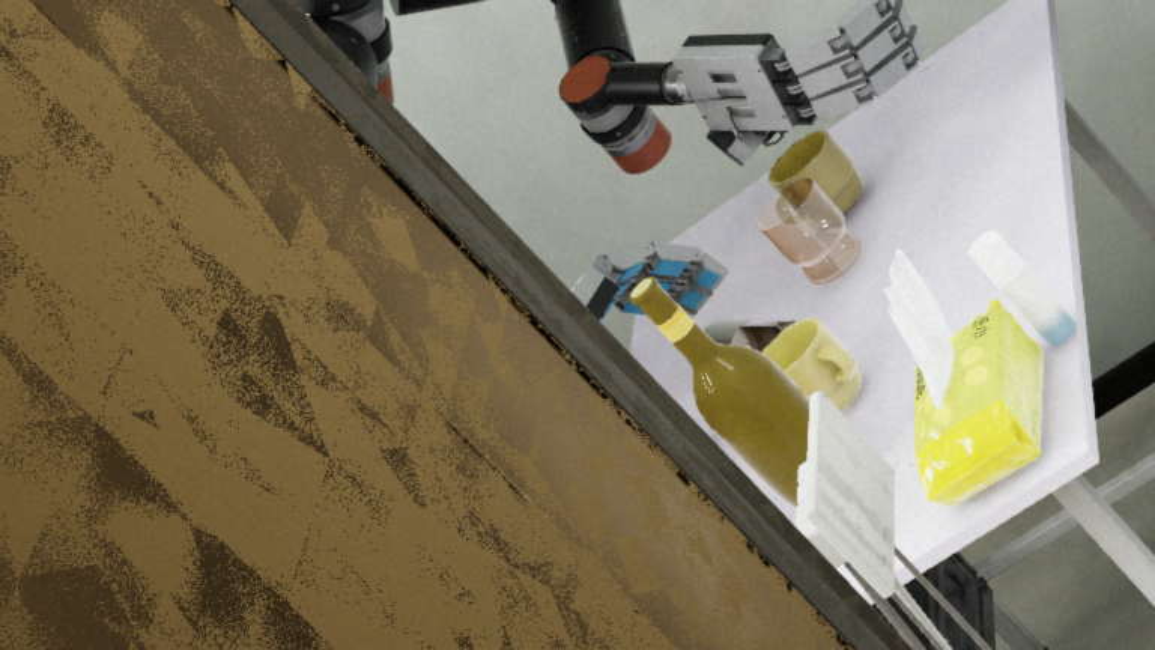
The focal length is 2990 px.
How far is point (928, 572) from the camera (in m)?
3.35
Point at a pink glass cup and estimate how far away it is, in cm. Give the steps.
Location: (812, 246)
Opposite edges: (776, 194), (848, 272)
Size in the image = sqrt((848 - 776)^2 + (272 - 194)^2) = 106 px
Physical size ≈ 11.7 cm
Depth = focal length * physical size / size in the image = 2990 * 11.7 / 106 = 330.0 cm
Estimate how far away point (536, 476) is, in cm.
165.2
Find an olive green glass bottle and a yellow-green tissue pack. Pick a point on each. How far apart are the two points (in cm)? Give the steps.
Olive green glass bottle: pixel (767, 399), depth ≈ 271.3 cm
Yellow-green tissue pack: pixel (996, 413), depth ≈ 253.1 cm
Offset in the image plane ≈ 18.2 cm
Depth offset = 271.3 - 253.1 = 18.2 cm
Straight-line distance = sqrt(offset in the image plane^2 + depth offset^2) = sqrt(18.2^2 + 18.2^2) = 25.7 cm
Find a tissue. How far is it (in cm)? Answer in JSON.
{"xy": [904, 310], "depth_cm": 261.0}
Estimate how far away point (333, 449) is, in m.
1.49
